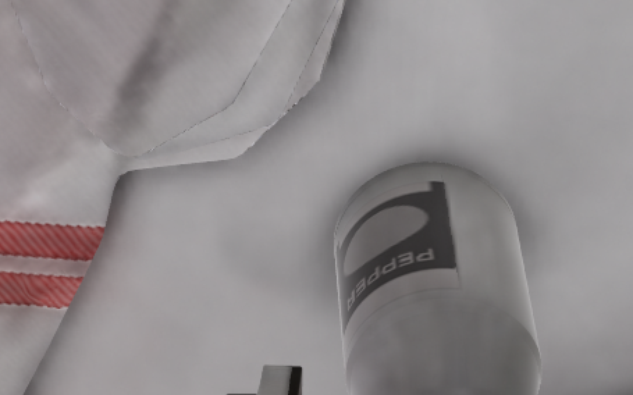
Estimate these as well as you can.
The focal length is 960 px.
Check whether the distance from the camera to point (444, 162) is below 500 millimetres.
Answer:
yes
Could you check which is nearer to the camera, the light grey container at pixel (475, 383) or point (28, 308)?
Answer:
light grey container at pixel (475, 383)
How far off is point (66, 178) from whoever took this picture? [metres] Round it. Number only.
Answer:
0.22
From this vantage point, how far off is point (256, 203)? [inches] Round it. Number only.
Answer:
9
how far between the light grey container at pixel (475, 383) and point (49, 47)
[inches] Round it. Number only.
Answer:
4
